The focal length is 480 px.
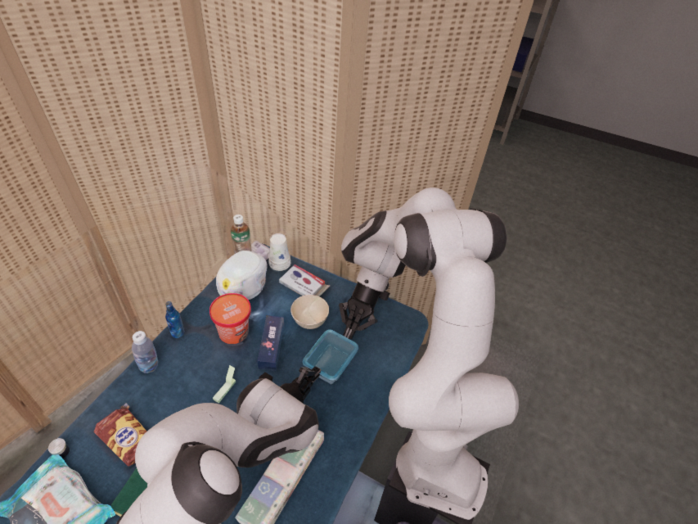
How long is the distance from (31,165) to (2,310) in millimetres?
520

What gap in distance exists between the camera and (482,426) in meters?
0.944

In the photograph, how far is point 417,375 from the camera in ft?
3.079

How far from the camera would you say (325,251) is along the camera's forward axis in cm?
179.1

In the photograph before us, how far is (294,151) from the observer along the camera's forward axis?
155.3 centimetres

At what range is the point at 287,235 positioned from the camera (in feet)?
6.004

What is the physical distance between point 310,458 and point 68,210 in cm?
118.9

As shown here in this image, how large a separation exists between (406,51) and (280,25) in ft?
1.135

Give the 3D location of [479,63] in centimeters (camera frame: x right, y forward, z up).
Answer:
(36.9, 138.1, 56.1)

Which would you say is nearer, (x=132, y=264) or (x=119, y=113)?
(x=119, y=113)

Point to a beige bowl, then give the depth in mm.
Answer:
[303, 308], 1524 mm

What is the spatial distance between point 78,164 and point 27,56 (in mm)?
353

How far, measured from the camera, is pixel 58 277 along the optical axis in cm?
172.1

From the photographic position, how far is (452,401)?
3.026ft

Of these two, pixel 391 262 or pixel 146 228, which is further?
pixel 146 228

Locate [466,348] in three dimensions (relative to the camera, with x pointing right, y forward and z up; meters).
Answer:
(0.212, 0.879, -0.155)

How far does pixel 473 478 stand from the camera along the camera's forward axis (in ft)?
3.718

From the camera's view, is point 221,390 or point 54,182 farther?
point 54,182

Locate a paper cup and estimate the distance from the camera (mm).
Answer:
(276, 255), 1614 mm
